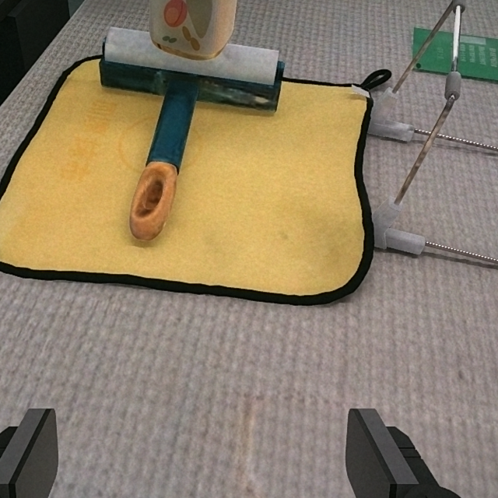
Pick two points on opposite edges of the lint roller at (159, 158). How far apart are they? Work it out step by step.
Physical span ≈ 2.7 cm
Edge pixels: (148, 155), (180, 165)
Span in the image = sqrt((180 - 148)^2 + (165 - 155)^2) = 34 px
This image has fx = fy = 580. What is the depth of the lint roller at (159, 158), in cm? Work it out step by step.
Depth = focal length * physical span / span in the image = 580 * 2.7 / 34 = 46.1 cm
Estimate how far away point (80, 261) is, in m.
0.406
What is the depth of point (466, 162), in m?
0.508
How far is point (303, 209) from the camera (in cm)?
44.9
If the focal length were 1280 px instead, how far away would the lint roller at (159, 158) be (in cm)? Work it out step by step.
Depth = focal length * physical span / span in the image = 1280 * 2.7 / 34 = 101.6 cm
